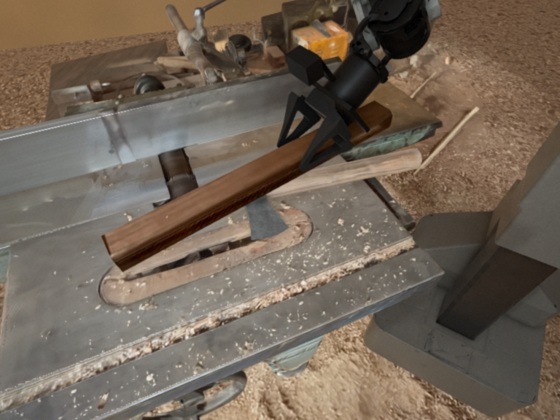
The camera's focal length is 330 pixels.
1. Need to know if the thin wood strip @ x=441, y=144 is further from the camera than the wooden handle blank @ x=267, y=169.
yep
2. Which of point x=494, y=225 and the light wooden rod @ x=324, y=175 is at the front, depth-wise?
light wooden rod @ x=324, y=175
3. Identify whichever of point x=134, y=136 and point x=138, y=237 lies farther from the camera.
point x=134, y=136
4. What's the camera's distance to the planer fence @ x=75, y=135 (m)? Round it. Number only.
0.60
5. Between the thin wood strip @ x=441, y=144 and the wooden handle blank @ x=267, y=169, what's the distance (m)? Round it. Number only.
2.04
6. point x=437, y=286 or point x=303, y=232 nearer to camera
point x=303, y=232
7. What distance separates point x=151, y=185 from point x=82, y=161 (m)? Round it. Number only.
0.14
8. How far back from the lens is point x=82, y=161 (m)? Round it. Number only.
0.64
